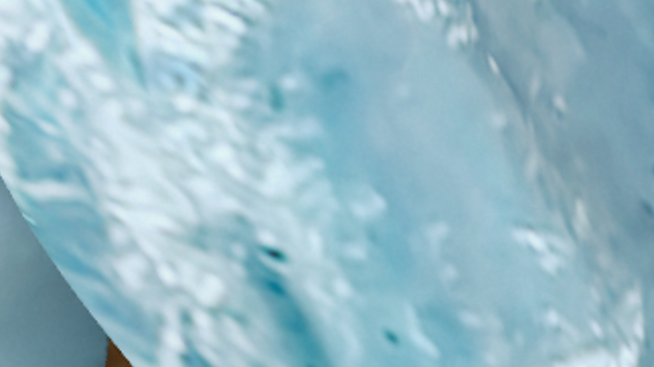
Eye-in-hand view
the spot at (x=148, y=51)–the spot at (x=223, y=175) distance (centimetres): 1.7
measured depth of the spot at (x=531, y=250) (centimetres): 19.7
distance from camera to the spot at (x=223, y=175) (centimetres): 19.8
